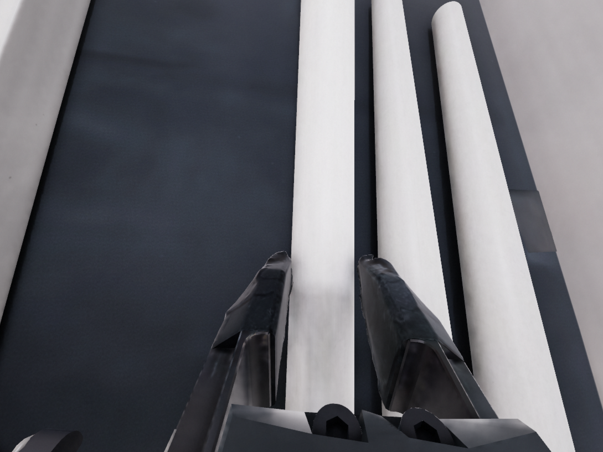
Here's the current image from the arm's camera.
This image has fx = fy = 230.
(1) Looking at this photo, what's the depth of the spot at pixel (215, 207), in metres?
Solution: 0.156
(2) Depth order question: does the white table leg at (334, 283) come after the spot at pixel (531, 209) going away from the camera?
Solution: no
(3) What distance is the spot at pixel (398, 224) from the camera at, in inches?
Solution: 5.6
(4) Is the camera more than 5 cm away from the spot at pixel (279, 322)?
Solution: yes
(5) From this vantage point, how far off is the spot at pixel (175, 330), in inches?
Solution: 5.3
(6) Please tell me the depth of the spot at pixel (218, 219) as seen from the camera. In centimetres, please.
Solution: 15.4
